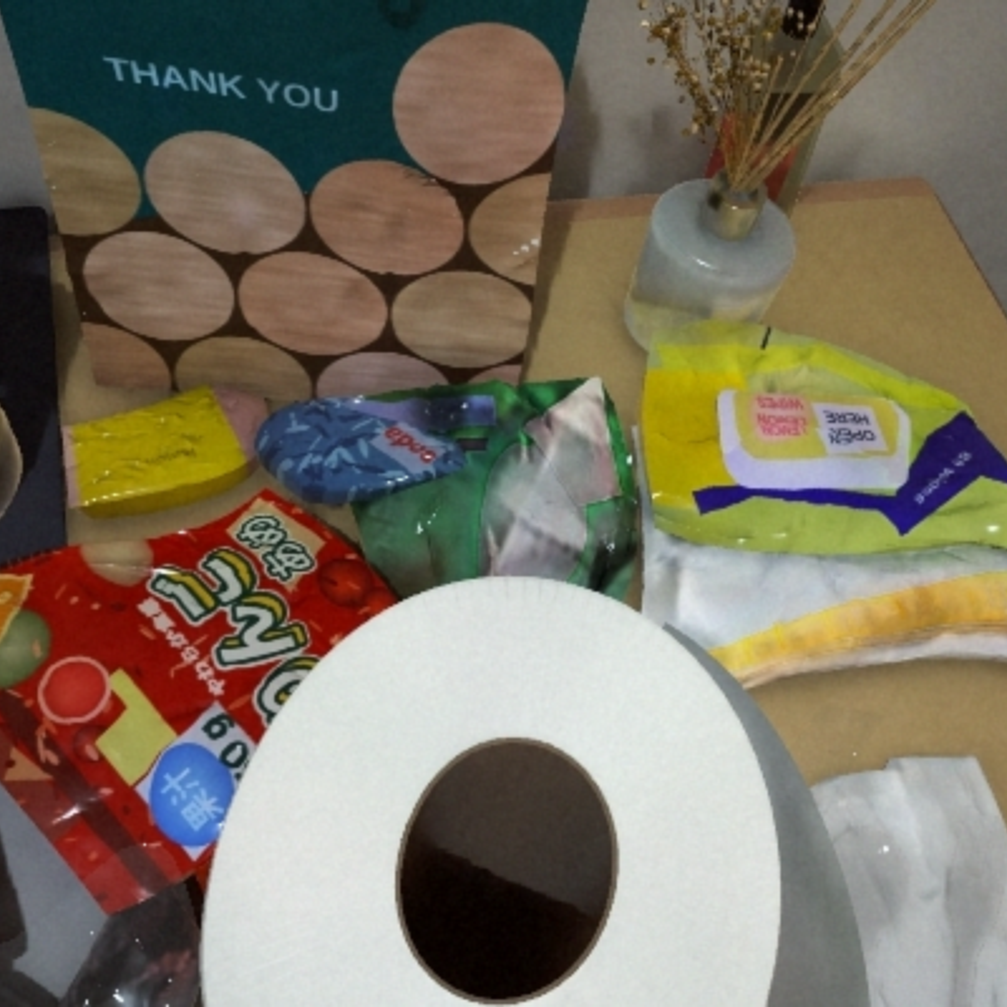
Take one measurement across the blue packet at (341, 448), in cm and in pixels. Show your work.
Real span: about 8.1 cm
Endpoints: (261, 465), (425, 432)
Span in pixels = sqrt((425 - 261)^2 + (465 - 432)^2) = 167 px
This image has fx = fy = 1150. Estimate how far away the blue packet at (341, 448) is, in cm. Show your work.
Distance = focal length * real span / span in pixels = 1150 * 8.1 / 167 = 55.8 cm
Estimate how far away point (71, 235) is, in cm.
49.7
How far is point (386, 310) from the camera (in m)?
0.539
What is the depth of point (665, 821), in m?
0.209
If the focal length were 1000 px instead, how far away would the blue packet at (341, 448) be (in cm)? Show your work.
Distance = focal length * real span / span in pixels = 1000 * 8.1 / 167 = 48.5 cm
